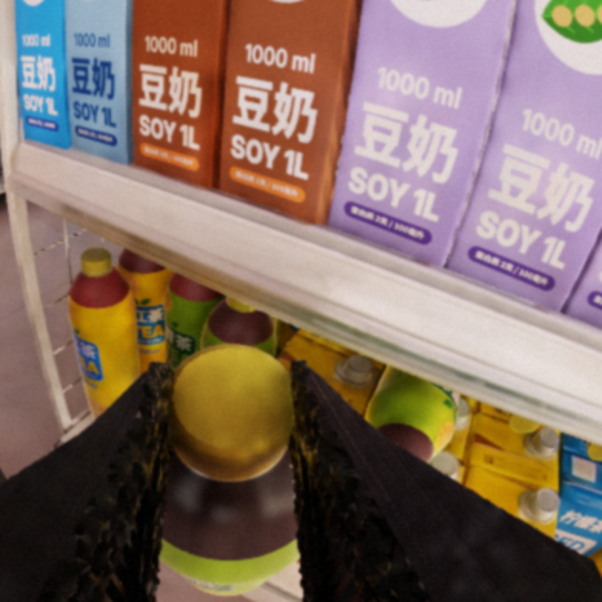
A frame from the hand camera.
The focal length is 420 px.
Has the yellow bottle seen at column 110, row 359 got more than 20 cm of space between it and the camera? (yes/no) Yes.
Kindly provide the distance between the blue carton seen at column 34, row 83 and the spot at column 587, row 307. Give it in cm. 37.6
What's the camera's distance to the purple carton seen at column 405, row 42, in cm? 14.7
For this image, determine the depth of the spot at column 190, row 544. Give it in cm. 10.0
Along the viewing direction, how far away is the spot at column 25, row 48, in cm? 22.0
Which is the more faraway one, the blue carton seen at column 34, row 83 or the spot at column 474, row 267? blue carton seen at column 34, row 83
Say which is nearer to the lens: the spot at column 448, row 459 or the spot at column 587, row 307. spot at column 587, row 307
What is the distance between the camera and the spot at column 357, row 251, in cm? 20.2
